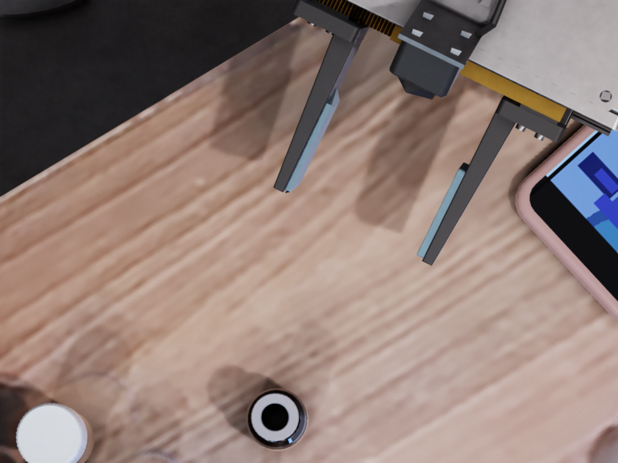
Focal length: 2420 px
In this photo, of pixel (55, 131) and pixel (371, 22), the more distant one is pixel (55, 131).
The z-distance from the camera to pixel (564, 10) is 92.2 cm.
The camera depth at the small dark bottle at (283, 419) is 100.5 cm.
